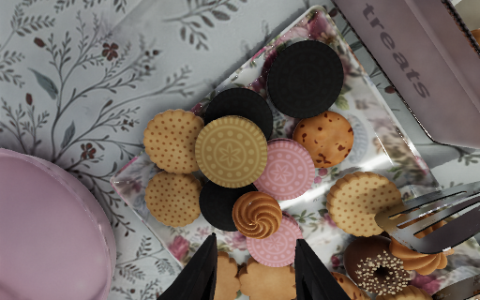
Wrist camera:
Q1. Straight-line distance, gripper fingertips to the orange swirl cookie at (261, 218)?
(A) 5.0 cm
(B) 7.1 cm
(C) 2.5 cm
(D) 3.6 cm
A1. D

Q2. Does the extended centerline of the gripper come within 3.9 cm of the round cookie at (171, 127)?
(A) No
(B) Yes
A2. A

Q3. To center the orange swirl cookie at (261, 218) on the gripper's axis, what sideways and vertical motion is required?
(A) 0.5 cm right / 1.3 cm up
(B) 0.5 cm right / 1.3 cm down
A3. B

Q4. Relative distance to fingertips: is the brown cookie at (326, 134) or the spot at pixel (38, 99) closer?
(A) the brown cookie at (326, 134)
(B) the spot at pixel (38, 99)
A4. A

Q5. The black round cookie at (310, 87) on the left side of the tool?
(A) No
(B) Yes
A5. A

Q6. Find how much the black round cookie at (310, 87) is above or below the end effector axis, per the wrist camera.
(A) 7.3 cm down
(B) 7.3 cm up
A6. B

